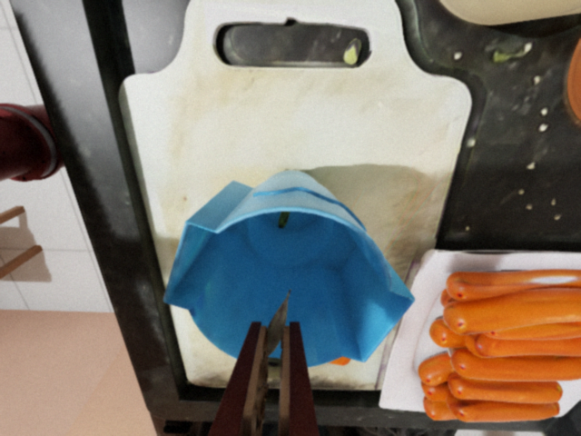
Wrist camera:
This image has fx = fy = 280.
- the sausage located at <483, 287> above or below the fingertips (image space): Above
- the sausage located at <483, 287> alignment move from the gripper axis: 16.7cm to the right, 2.7cm down
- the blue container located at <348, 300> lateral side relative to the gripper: Right
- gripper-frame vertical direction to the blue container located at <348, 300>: Down
